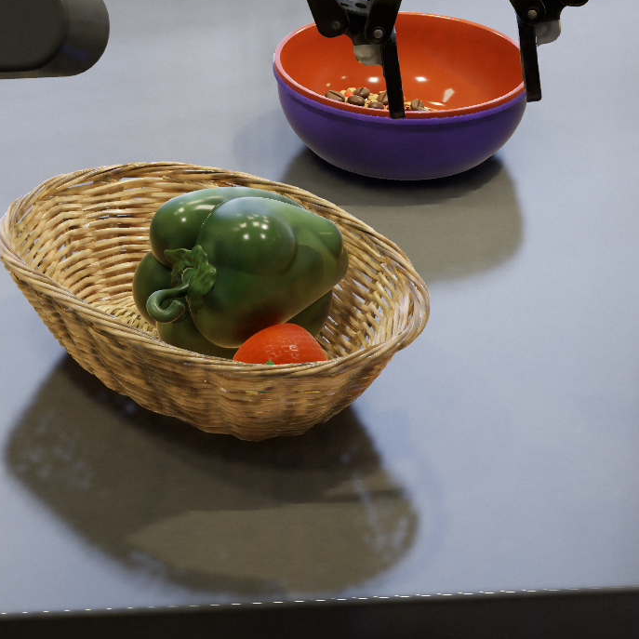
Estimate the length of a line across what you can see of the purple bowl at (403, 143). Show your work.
True size ≈ 11.6 cm
Edge pixels: (284, 115), (507, 141)
Size in the image = √((507 − 284)² + (141 − 115)²) = 225 px
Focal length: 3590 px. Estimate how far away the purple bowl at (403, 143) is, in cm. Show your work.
Depth = focal length × true size / size in the image = 3590 × 11.6 / 225 = 185.1 cm
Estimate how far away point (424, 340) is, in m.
1.699
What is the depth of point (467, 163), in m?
1.849
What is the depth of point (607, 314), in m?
1.732
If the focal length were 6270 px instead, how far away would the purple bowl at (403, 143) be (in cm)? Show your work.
Depth = focal length × true size / size in the image = 6270 × 11.6 / 225 = 323.3 cm
